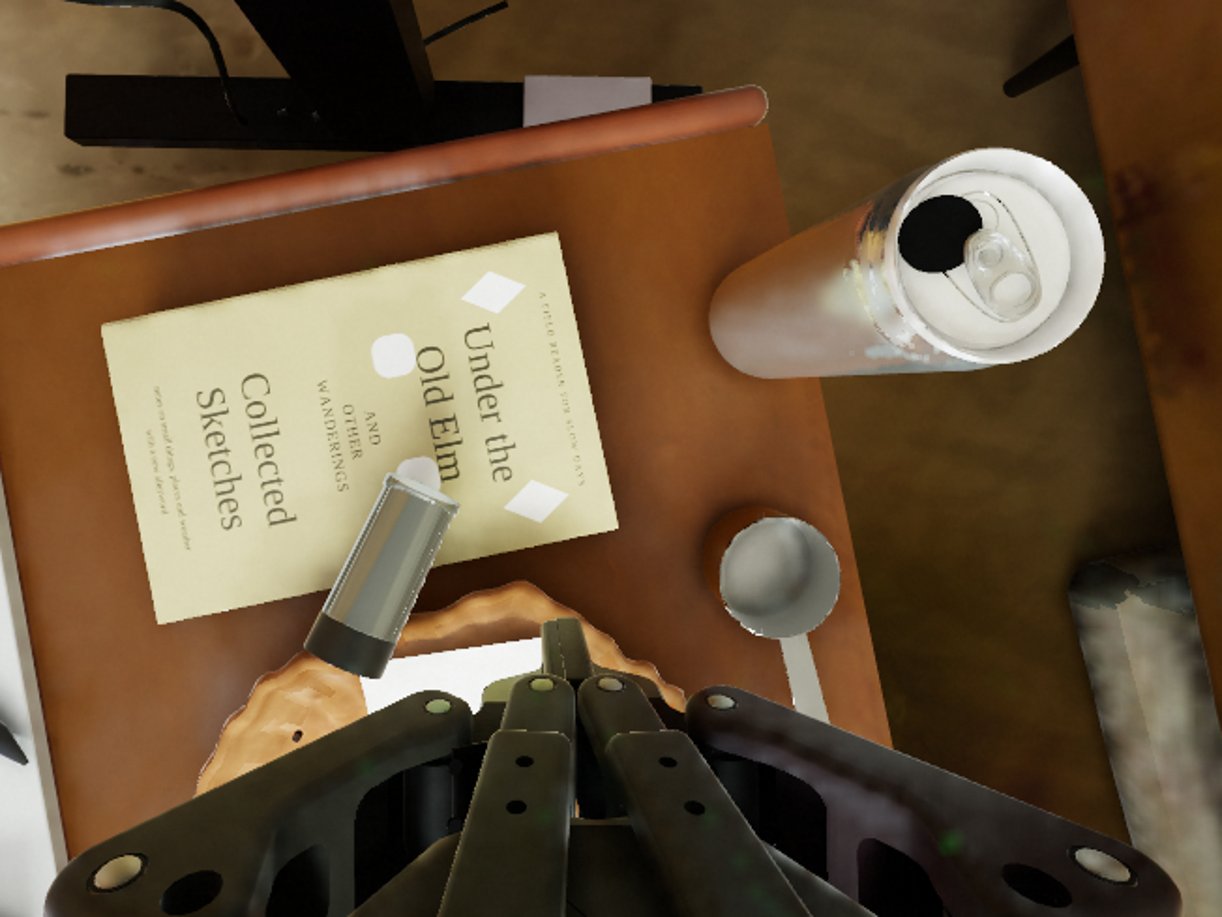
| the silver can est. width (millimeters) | 51 |
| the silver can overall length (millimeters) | 136 |
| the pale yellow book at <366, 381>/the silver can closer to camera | silver can |
